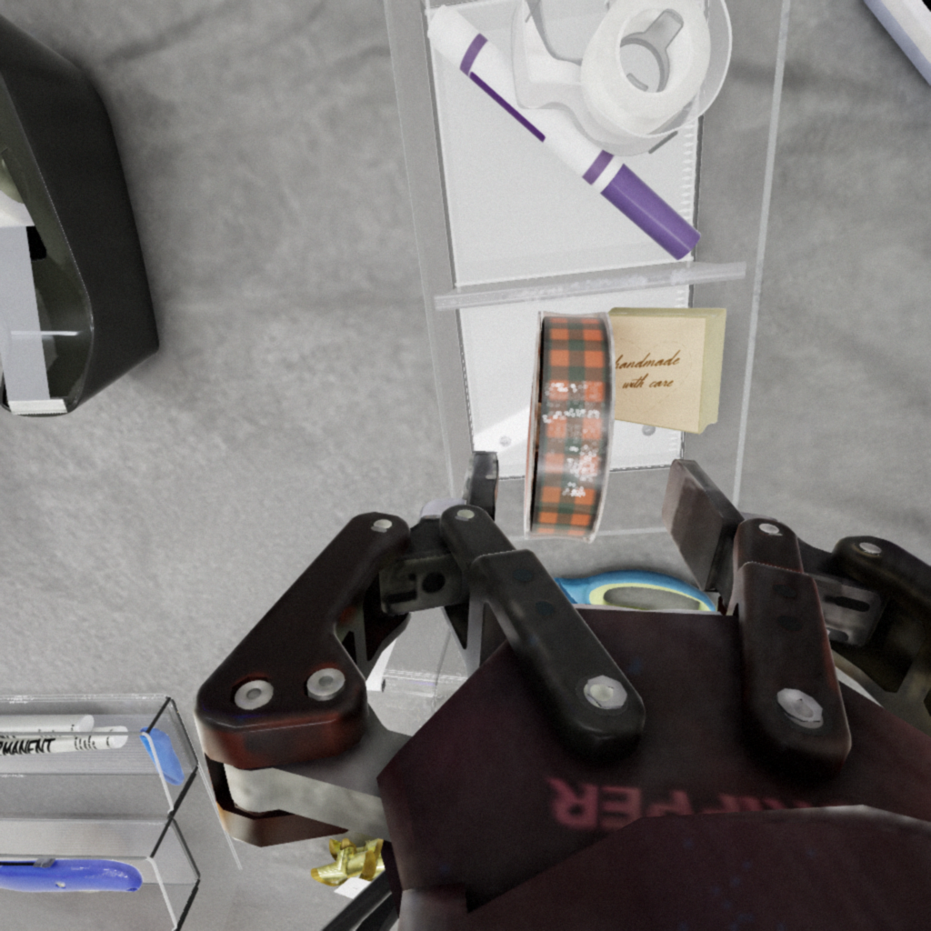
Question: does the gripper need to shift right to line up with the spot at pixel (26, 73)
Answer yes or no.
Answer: No

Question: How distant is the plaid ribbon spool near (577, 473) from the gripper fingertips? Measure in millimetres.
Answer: Something like 16 millimetres.

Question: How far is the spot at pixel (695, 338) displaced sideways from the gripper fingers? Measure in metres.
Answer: That's 0.054 metres right.

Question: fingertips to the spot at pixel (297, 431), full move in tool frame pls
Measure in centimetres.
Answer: Move 13.7 centimetres left, 3.0 centimetres down and 11.7 centimetres forward.

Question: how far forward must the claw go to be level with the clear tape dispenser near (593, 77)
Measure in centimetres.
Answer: Approximately 9.0 centimetres.

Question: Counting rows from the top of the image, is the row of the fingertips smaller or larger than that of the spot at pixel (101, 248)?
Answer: The row number is larger for the fingertips.

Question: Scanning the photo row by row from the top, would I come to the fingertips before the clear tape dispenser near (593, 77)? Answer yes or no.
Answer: No.

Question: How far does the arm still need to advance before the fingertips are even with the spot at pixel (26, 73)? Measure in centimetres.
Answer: Around 7.5 centimetres to go.

